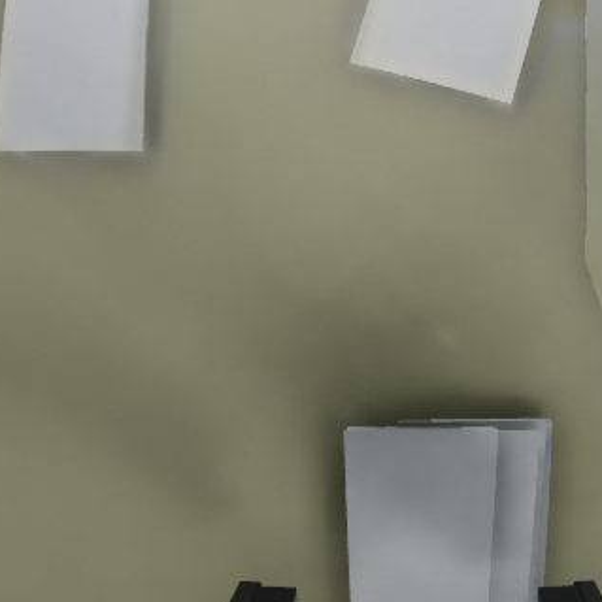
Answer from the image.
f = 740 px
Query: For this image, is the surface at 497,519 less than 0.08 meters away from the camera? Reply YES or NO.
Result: NO
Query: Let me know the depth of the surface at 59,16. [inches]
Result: Around 6.2 inches
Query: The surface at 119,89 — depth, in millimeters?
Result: Around 160 millimeters
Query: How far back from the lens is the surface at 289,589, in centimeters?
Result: Around 14.3 centimeters
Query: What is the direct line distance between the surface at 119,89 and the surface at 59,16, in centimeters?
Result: Around 2.4 centimeters
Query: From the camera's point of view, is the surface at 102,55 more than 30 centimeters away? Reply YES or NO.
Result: NO
